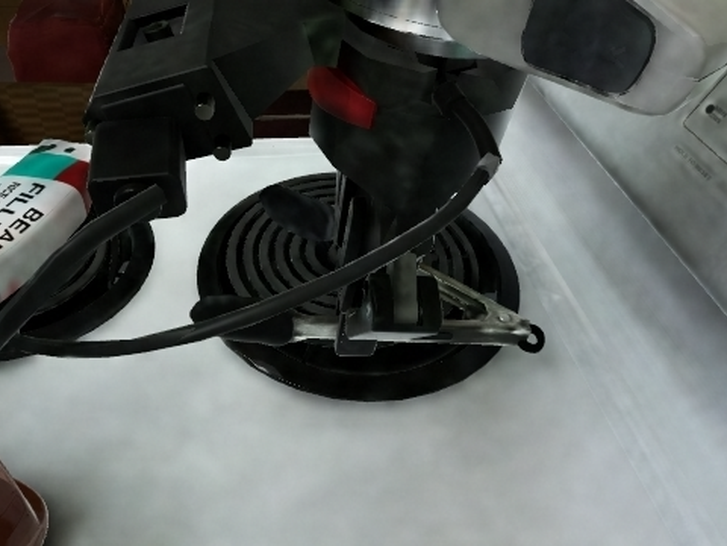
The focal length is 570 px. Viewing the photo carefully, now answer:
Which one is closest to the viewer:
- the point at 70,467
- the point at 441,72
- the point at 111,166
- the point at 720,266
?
the point at 111,166

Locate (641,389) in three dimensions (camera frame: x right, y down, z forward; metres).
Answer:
(0.177, 0.074, 0.375)

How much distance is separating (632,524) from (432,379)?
13.1 centimetres

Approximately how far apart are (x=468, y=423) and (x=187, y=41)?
28.6cm

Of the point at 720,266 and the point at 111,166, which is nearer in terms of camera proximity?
the point at 111,166

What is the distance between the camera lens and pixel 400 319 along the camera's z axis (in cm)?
21.0

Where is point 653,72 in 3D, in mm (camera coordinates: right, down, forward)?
(68, -47, 138)

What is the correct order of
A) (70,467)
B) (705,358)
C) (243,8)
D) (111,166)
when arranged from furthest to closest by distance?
(705,358) → (70,467) → (243,8) → (111,166)

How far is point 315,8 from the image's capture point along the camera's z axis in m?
0.169

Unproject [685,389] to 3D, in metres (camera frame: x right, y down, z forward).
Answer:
(0.200, 0.072, 0.367)

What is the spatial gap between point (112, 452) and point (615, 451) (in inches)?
11.60

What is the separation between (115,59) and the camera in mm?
132

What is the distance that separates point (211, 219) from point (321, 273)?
11.6 cm

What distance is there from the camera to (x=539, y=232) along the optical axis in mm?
483

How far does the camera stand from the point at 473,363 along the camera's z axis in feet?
1.249

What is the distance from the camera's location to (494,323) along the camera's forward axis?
318 mm

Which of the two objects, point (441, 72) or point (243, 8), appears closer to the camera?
point (243, 8)

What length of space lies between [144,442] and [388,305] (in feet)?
0.650

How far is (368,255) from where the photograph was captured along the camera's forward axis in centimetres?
12.3

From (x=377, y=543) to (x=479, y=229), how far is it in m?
0.268

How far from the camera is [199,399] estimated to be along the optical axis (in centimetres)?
34.7

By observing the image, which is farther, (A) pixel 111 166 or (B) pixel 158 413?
(B) pixel 158 413

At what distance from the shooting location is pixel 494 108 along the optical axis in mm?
188
